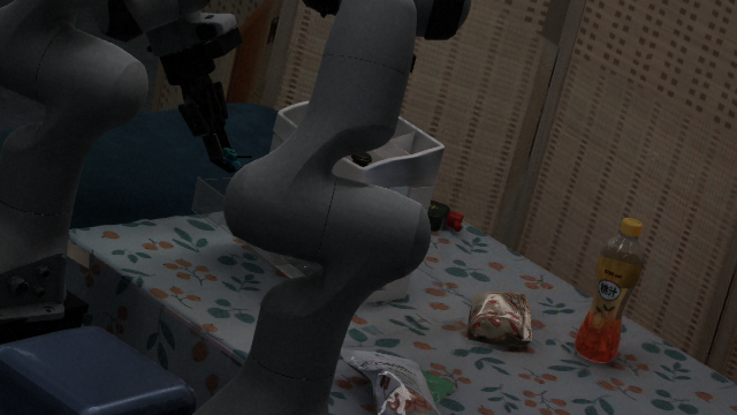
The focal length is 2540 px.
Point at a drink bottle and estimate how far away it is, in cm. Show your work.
Location: (605, 331)
Opposite edges: (592, 360), (628, 235)
Apparent size = sqrt((628 - 592)^2 + (360 - 235)^2) = 130 px
Physical size ≈ 19.8 cm
Distance from the camera = focal length * physical size / apparent size = 2540 * 19.8 / 130 = 386.9 cm
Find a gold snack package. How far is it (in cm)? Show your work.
Location: (496, 325)
Opposite edges: (468, 316), (530, 320)
Apparent size = sqrt((530 - 468)^2 + (320 - 316)^2) = 62 px
Physical size ≈ 9.4 cm
Distance from the camera = focal length * physical size / apparent size = 2540 * 9.4 / 62 = 385.1 cm
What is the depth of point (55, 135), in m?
3.356
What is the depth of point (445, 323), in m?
3.755
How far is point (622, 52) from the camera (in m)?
4.192
